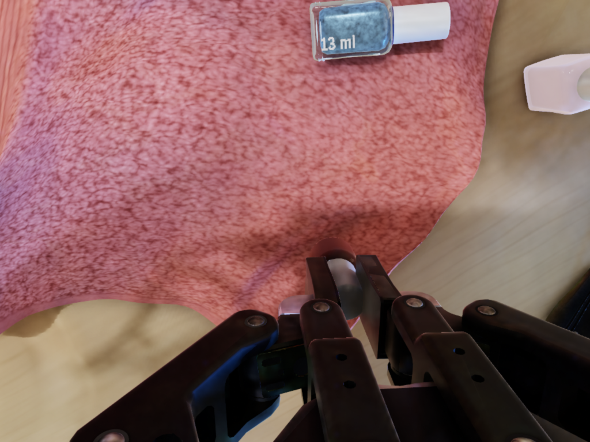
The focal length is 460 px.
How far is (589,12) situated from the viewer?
0.266 metres

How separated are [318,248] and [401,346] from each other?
69 millimetres

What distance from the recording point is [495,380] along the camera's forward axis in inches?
3.55

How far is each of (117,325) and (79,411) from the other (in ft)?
0.241

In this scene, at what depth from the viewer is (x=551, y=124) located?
28.4 centimetres

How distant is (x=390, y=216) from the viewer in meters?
0.252

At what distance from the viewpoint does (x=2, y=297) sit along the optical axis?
23.9cm

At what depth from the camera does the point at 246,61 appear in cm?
24.1

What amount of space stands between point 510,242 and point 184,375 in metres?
0.268

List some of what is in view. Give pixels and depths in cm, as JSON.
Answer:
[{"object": "blue nail polish bottle", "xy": [371, 18], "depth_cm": 22.1}, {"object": "pink nail polish bottle", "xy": [562, 96], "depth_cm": 24.3}]

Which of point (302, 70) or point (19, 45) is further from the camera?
point (302, 70)

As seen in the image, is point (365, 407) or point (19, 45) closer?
point (365, 407)

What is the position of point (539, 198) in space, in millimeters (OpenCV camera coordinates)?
(160, -15, 299)

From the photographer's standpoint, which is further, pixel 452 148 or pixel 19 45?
pixel 452 148

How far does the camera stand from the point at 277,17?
0.792 feet

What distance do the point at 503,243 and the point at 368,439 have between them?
0.264 meters

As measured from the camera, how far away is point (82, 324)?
298 millimetres

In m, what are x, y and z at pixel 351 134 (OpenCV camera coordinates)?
(0.032, -0.049, 0.258)
